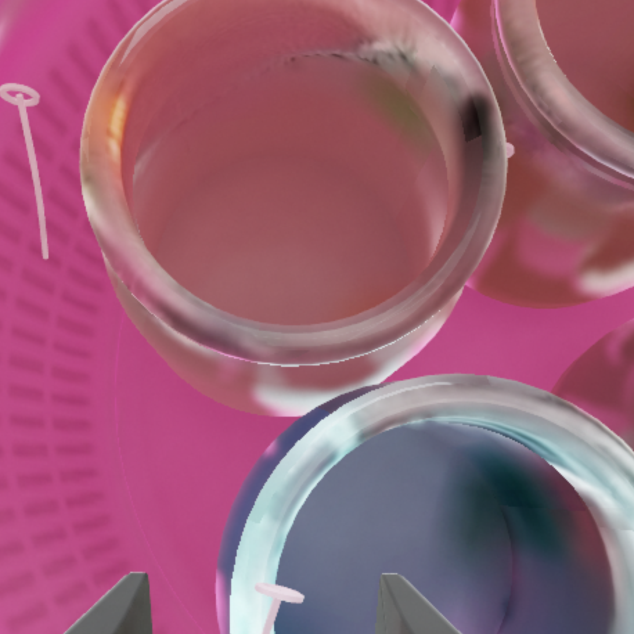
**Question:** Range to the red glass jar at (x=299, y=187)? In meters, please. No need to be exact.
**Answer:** About 0.23 m from the camera.

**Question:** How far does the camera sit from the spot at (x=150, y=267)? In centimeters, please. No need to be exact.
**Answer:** About 13 cm from the camera.

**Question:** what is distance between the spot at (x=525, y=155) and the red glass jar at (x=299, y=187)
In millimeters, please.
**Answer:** Best guess: 83 mm.

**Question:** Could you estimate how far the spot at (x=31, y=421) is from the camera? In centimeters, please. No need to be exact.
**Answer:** It's roughly 18 cm from the lens.

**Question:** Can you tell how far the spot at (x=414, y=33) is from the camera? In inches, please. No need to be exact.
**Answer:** The depth is 6 in.

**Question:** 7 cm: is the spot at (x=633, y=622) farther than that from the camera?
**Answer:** yes

